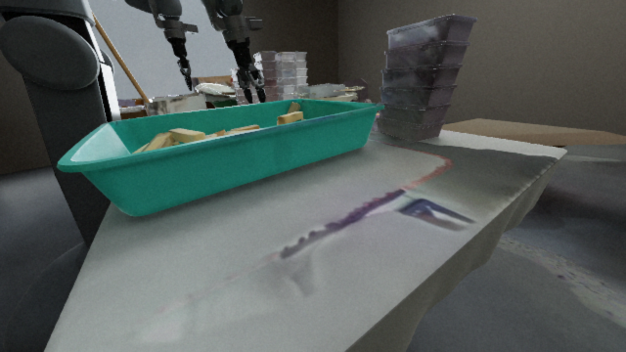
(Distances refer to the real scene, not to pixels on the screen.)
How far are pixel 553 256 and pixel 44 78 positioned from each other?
1.82 m

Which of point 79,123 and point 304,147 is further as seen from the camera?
point 79,123

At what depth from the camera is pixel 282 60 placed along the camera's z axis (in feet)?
2.87

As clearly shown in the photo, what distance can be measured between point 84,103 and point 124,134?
20.1 cm

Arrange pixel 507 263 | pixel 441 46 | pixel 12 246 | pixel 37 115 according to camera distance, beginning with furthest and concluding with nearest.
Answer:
pixel 12 246 → pixel 507 263 → pixel 37 115 → pixel 441 46

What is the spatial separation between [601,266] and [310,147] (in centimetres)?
137.4

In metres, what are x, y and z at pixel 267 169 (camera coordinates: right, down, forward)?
(-0.074, -0.010, 0.337)

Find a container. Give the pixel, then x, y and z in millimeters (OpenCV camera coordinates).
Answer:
(415, 132), at (236, -100, 481)

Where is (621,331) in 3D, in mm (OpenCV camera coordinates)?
(973, 492, 657)

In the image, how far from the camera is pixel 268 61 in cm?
84.4

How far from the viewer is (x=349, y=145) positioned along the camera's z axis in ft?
1.40

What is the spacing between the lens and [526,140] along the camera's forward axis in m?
1.12

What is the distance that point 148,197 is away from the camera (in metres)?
0.26

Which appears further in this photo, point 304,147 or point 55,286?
point 55,286

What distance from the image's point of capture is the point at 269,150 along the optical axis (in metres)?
0.32

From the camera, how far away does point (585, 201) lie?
1.27 m

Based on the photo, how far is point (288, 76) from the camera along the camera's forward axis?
918 mm

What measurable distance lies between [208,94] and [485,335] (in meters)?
1.60
